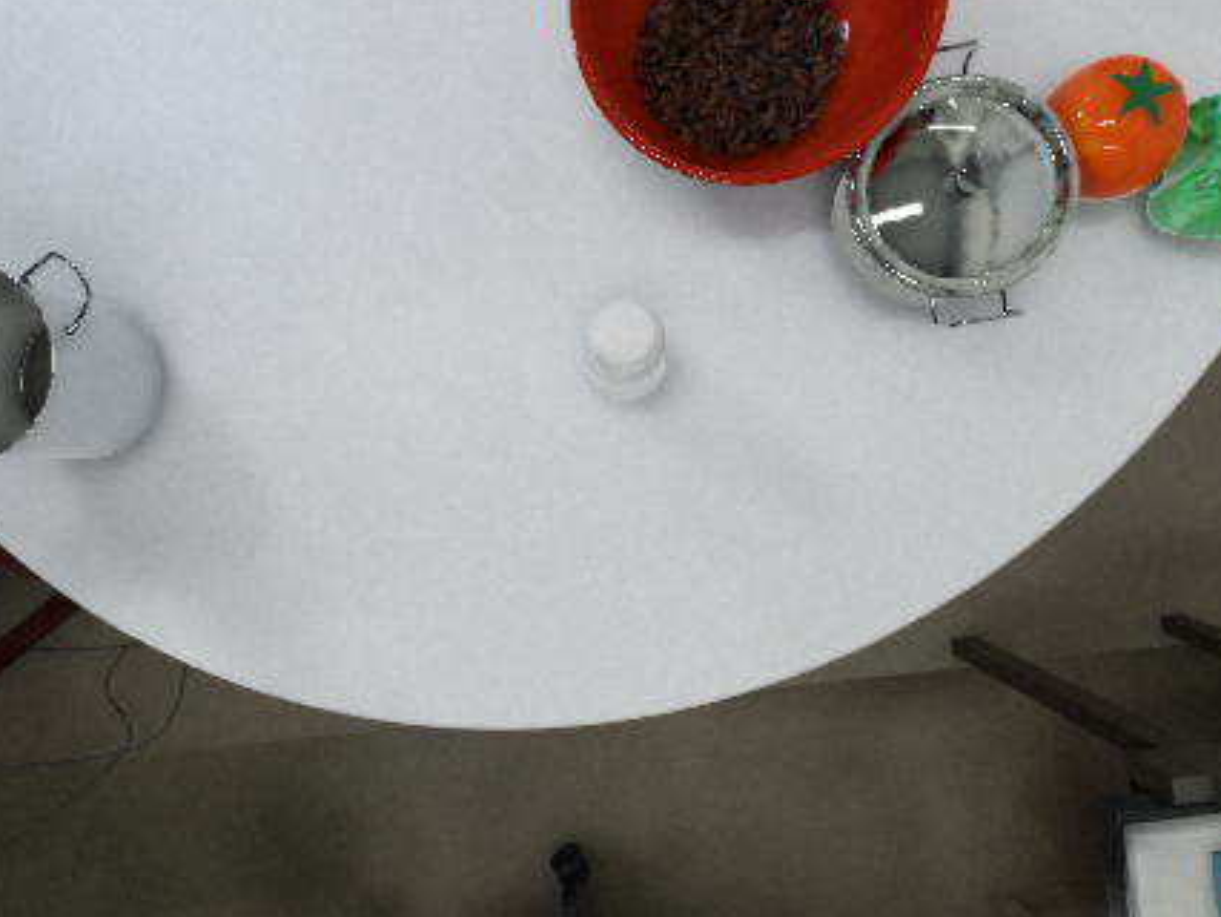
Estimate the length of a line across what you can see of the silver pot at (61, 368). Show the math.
Actual size ≈ 8.7 cm
Edge pixels: (6, 272), (24, 457)
Size in the image = √((24 − 6)² + (457 − 272)²) = 186 px
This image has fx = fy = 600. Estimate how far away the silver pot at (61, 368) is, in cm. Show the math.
Depth = focal length × actual size ÷ size in the image = 600 × 8.7 ÷ 186 = 28.1 cm
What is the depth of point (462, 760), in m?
1.088
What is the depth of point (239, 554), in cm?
34.1
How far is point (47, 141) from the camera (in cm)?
34.7
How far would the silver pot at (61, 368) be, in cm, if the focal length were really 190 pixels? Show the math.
Depth = focal length × actual size ÷ size in the image = 190 × 8.7 ÷ 186 = 8.9 cm
